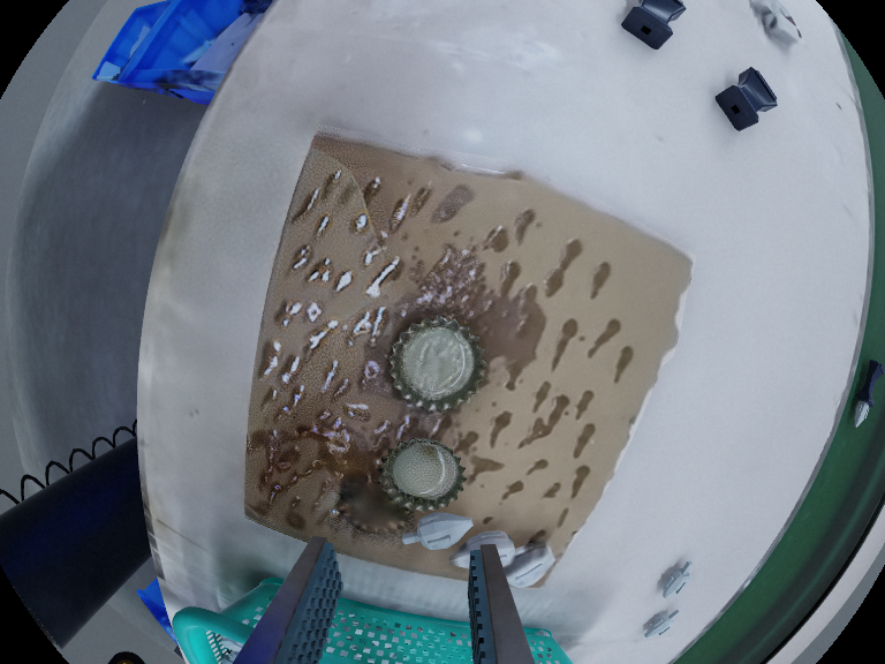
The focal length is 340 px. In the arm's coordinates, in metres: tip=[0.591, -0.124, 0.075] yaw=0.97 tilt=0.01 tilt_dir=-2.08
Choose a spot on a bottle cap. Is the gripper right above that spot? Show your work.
Bottle cap: pixel (448, 360)
Spot straight below the gripper: (412, 510)
Error right in the picture ≈ 0.014 m
Error up in the picture ≈ 0.063 m
Picture right, in the arm's axes = (cos(yaw), sin(yaw)) = (cos(0.97), sin(0.97)) = (0.565, 0.825)
Picture up, in the arm's axes = (-sin(yaw), cos(yaw)) = (-0.825, 0.565)
Move = error right · picture right + error up · picture up = 0.014 · (0.565, 0.825) + 0.063 · (-0.825, 0.565) = (-0.044, 0.047) m
Target = tip + move = (0.591, -0.124) + (-0.044, 0.047) = (0.547, -0.077) m
Length of the move = √((-0.044)² + 0.047²) = 0.064 m
Lined up (within 0.02 m)? 0.064 ≥ 0.02, so no
